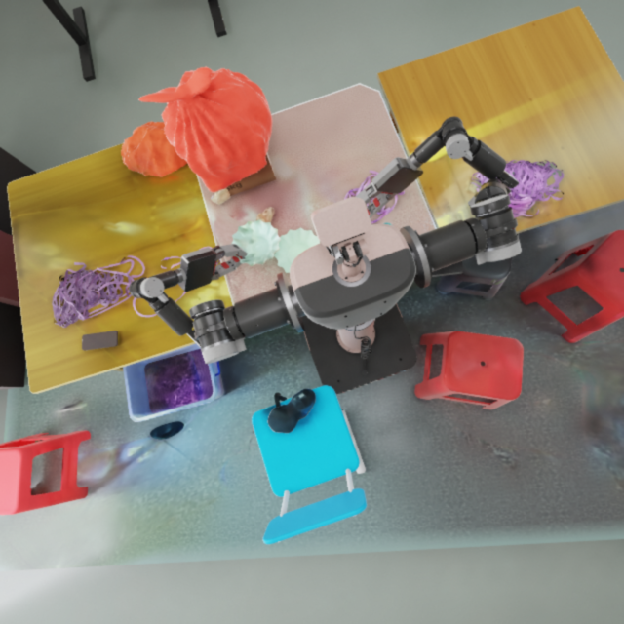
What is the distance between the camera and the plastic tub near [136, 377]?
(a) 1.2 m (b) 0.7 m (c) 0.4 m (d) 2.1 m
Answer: d
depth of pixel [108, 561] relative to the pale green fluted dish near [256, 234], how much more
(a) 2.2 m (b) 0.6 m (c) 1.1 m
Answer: b
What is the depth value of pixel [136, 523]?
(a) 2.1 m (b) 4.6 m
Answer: a
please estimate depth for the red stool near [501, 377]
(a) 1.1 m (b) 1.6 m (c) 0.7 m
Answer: b
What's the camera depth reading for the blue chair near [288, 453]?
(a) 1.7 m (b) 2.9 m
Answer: a
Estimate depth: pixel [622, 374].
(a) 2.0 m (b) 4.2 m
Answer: a
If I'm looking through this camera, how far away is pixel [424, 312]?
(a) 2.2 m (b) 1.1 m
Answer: a
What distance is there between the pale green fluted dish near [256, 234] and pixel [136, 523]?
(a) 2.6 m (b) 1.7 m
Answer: b
